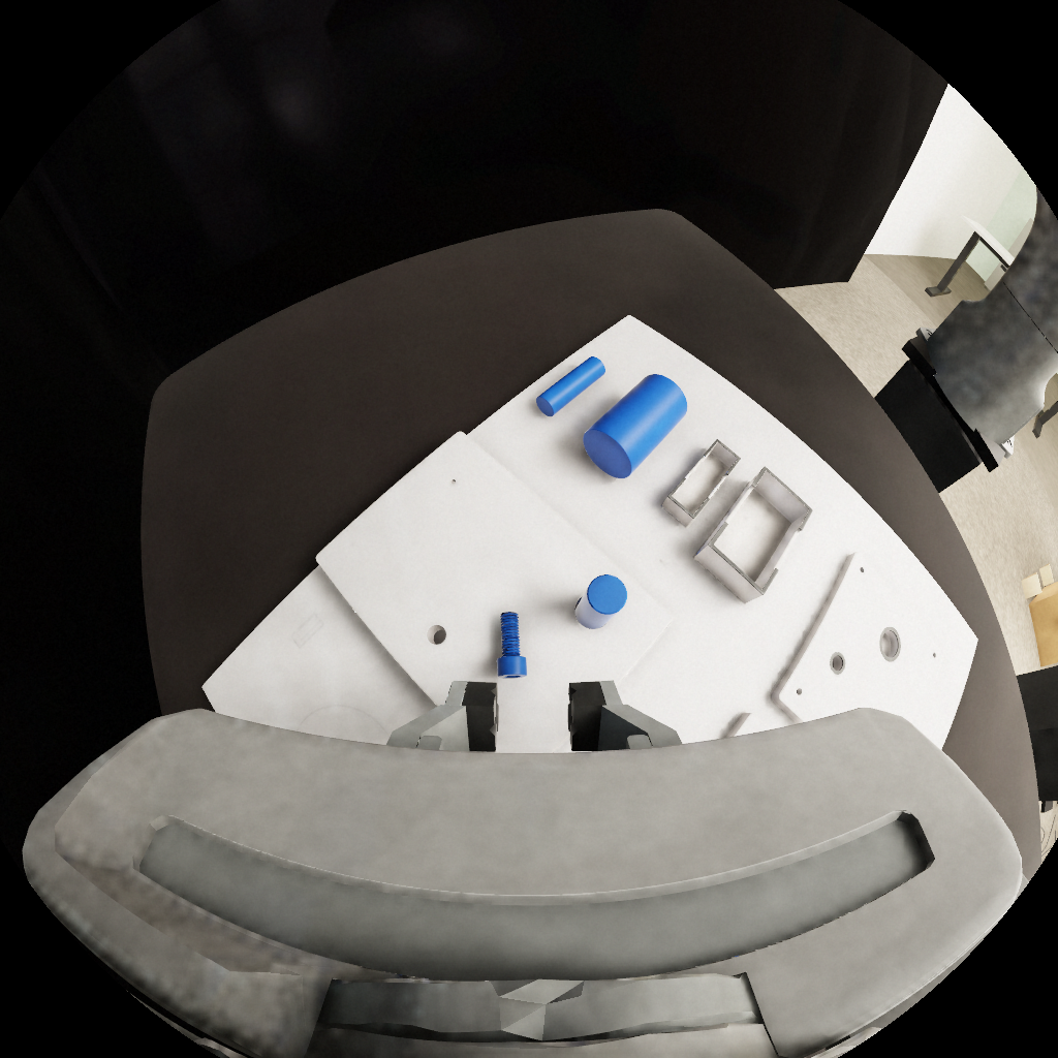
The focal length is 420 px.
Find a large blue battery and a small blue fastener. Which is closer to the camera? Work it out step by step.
Large blue battery: pixel (639, 427), depth ≈ 20.8 cm
Small blue fastener: pixel (518, 663), depth ≈ 17.0 cm
Depths: 17.0 < 20.8
Closer: small blue fastener
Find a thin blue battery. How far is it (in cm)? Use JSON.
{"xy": [561, 395], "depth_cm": 23.8}
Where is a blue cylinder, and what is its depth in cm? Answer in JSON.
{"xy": [600, 609], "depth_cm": 15.5}
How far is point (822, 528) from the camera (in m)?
0.22
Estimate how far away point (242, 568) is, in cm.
21.7
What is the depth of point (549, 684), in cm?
17.8
